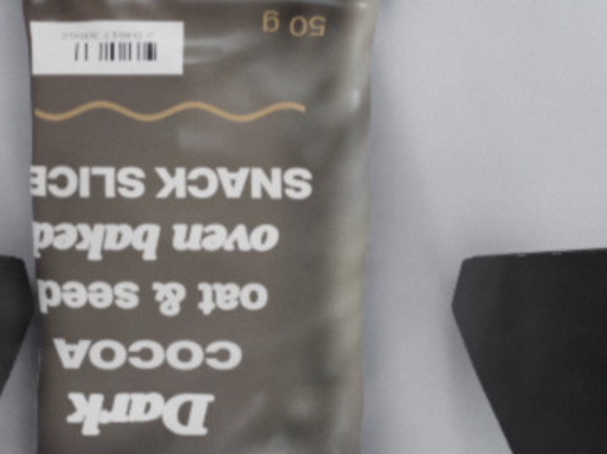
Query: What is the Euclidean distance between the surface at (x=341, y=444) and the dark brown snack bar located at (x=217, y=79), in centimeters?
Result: It's about 6.5 centimeters.
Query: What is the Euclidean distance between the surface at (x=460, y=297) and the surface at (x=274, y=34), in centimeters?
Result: It's about 5.4 centimeters.
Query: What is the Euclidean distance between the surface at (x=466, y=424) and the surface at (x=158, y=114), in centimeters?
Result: It's about 8.1 centimeters.
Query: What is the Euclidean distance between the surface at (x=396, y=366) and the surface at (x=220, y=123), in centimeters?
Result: It's about 5.7 centimeters.
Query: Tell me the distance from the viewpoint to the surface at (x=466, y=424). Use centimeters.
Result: 12.4 centimeters.
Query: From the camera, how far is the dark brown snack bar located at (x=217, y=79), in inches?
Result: Maybe 3.8 inches.
